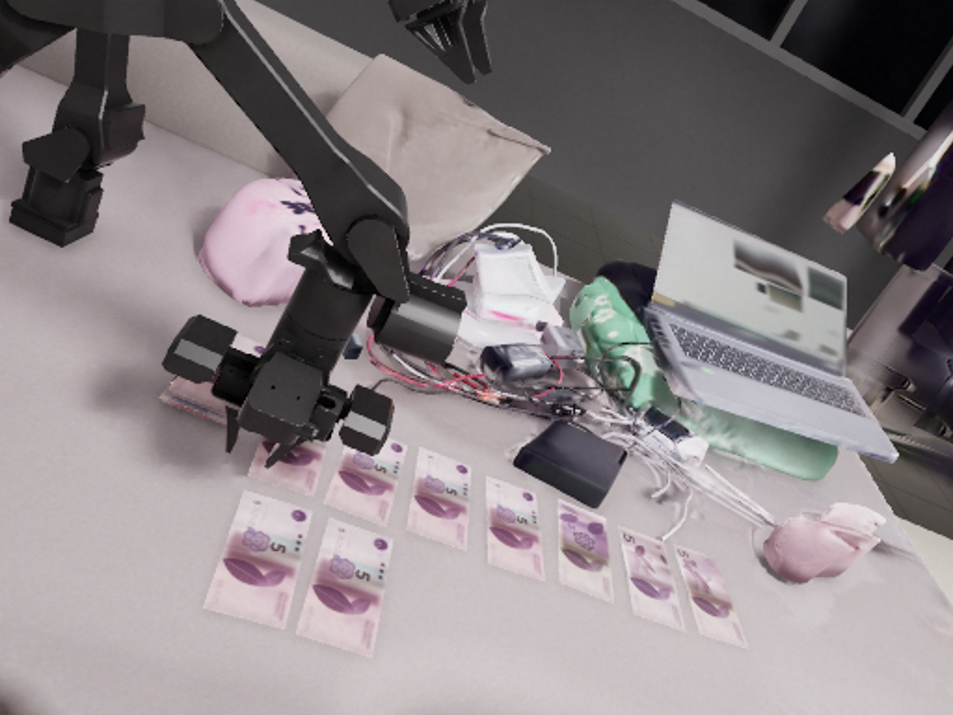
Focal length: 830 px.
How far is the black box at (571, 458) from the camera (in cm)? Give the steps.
True size: about 10.7 cm
Endpoints: (534, 439), (613, 481)
Size in the image = sqrt((613 - 534)^2 + (481 - 439)^2) = 89 px
Distance = focal length * true size / size in the image = 830 * 10.7 / 89 = 99.8 cm
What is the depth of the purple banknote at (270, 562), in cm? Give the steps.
True size: about 6.3 cm
Endpoints: (223, 548), (298, 571)
Size in the image = sqrt((298 - 223)^2 + (571 - 548)^2) = 78 px
Distance = focal length * true size / size in the image = 830 * 6.3 / 78 = 67.0 cm
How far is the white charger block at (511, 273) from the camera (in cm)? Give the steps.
True size: about 9.6 cm
Endpoints: (478, 273), (541, 273)
Size in the image = 541 - 478 = 63 px
Distance = focal length * true size / size in the image = 830 * 9.6 / 63 = 126.5 cm
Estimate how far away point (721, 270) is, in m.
1.461
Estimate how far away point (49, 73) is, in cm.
125.7
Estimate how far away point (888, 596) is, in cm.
113.9
